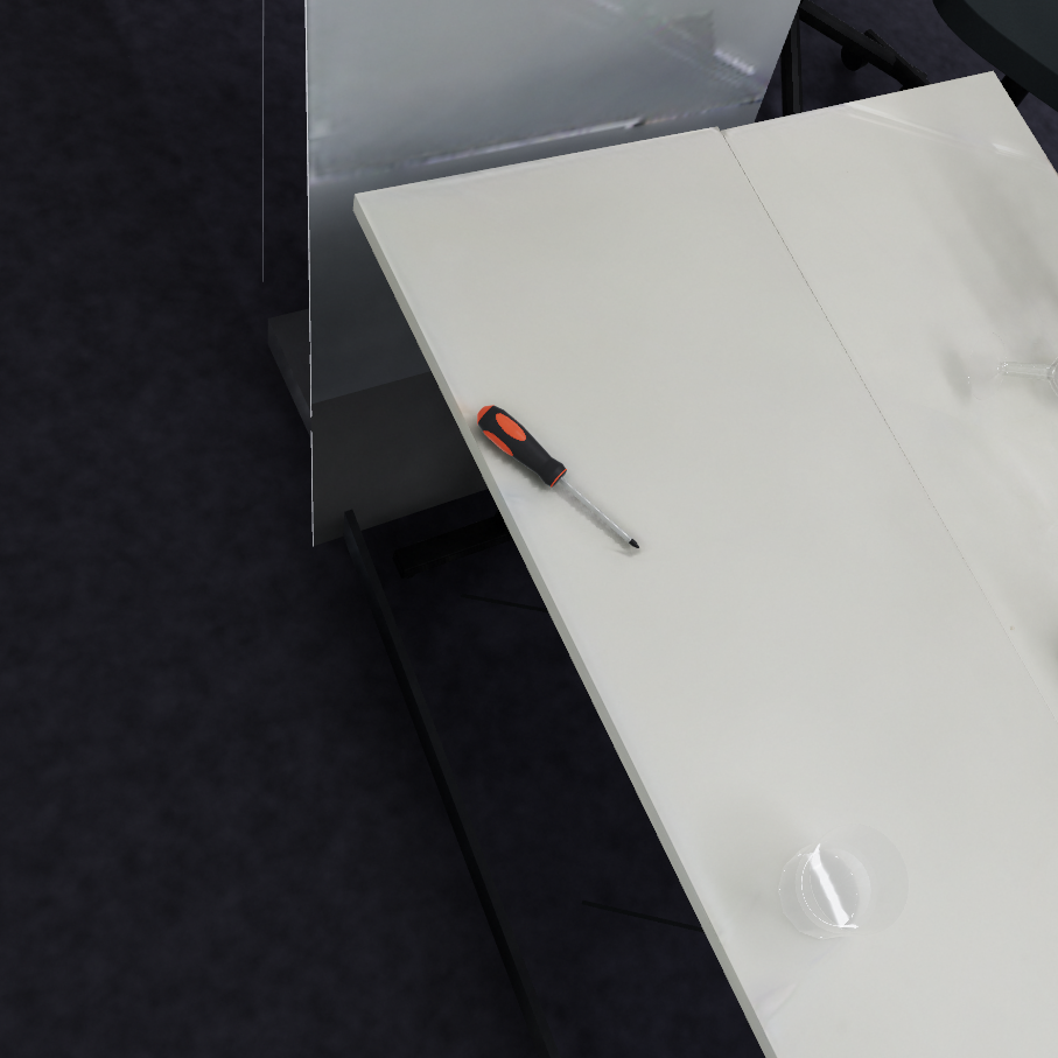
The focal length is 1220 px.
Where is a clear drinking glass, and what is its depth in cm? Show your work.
Location: (847, 859)
Endpoints: (778, 885), (908, 875)
Size in pixels = √((908 − 778)² + (885 − 875)²) = 130 px
True size ≈ 10.7 cm
Distance from the camera = focal length × true size / size in pixels = 1220 × 10.7 / 130 = 100.4 cm
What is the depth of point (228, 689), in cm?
164.5
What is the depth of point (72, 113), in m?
1.901
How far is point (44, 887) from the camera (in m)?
1.489
